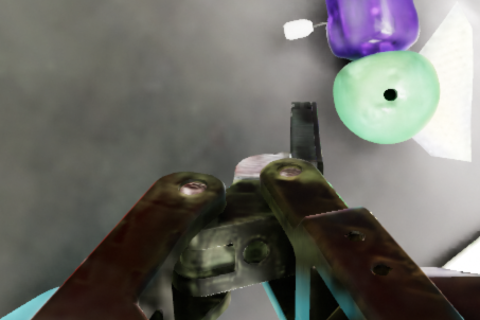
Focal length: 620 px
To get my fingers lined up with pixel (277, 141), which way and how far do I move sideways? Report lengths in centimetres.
4 cm to the left
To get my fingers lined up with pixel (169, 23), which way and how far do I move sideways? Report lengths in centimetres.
7 cm to the left
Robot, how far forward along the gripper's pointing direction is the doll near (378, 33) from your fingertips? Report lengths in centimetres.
3 cm
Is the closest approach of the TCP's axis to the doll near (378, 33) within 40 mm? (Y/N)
Y
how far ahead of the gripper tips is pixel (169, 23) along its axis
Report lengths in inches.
2 in
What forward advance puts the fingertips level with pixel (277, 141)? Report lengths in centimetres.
4 cm
